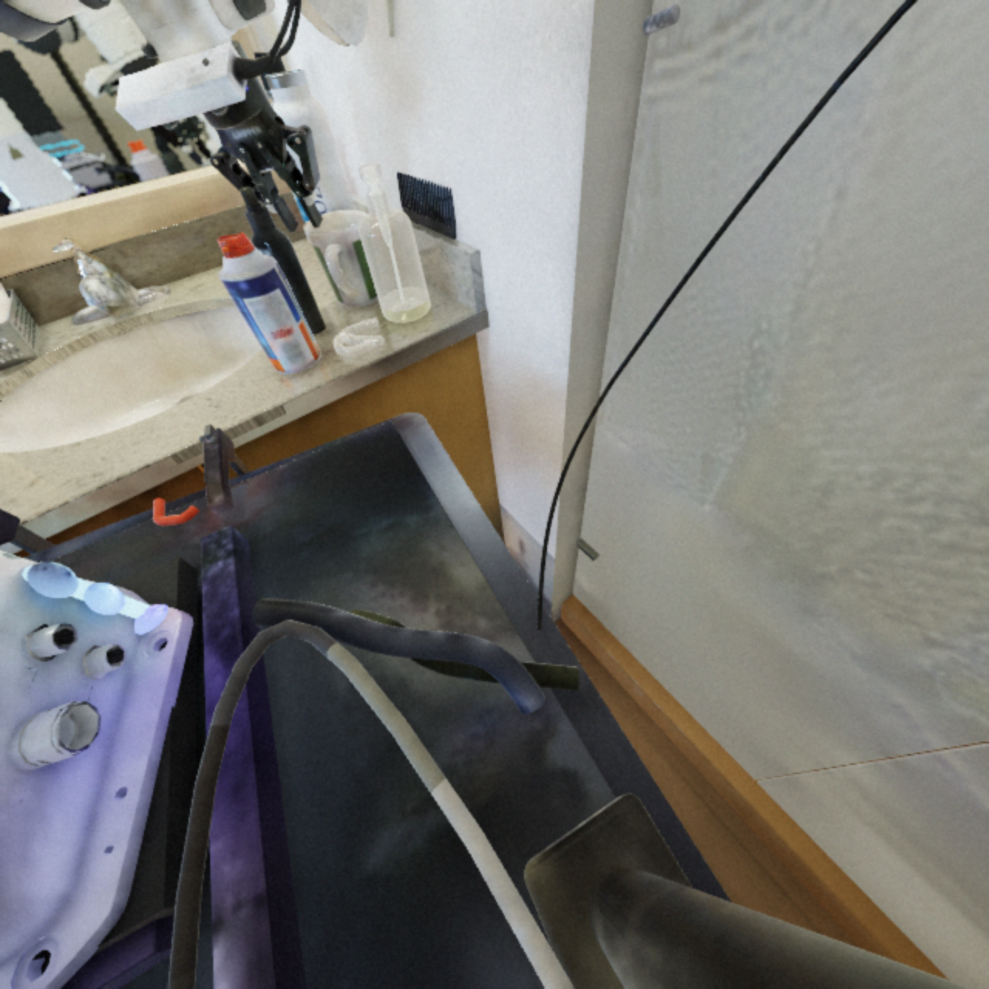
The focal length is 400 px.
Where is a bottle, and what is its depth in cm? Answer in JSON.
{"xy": [299, 351], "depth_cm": 51.4}
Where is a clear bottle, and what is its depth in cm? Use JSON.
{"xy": [401, 292], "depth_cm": 55.5}
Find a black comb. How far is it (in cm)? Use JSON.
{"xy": [425, 204], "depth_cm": 58.0}
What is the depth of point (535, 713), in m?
0.242
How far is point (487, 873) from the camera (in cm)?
15.2
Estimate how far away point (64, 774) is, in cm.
18.9
